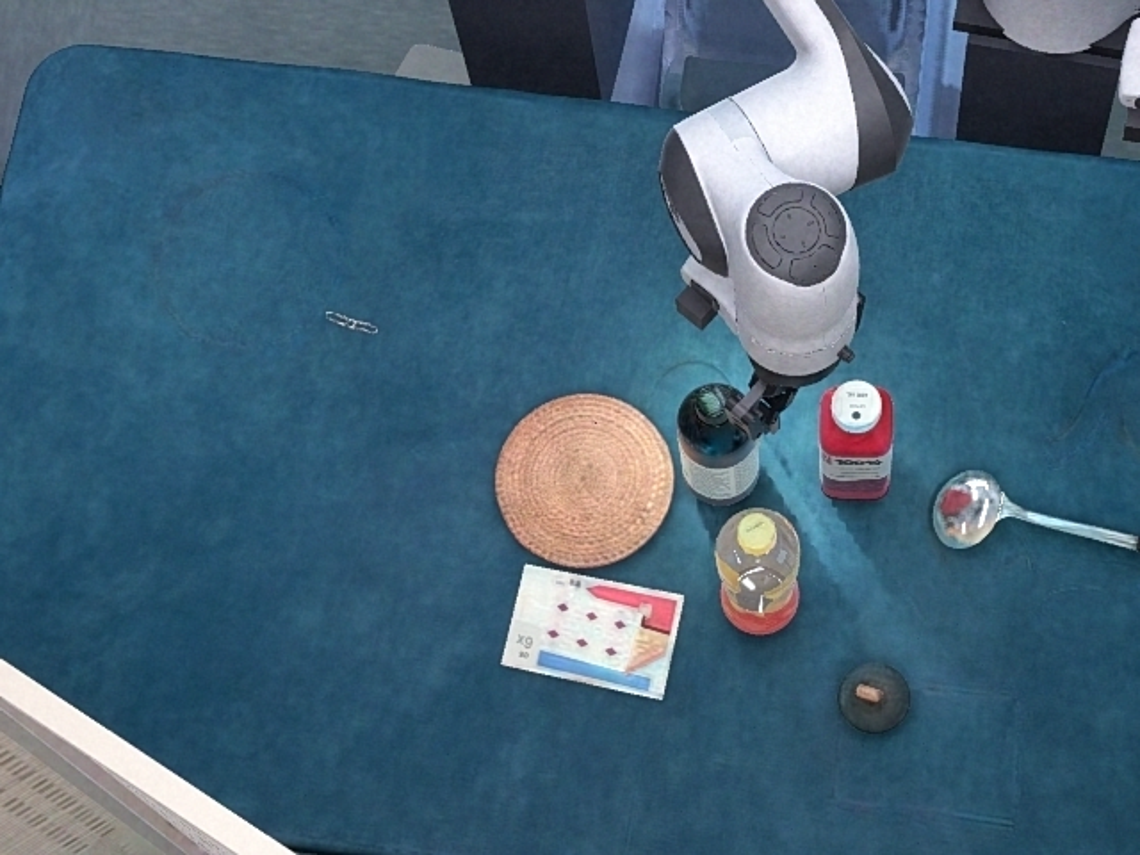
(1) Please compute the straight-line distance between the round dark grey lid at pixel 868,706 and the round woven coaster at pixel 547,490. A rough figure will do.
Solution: 33 cm.
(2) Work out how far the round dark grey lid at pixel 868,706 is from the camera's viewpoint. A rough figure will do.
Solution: 241 cm.
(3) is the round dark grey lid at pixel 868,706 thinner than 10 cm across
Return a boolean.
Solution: True
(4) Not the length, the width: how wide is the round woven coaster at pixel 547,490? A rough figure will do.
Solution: 15 cm.
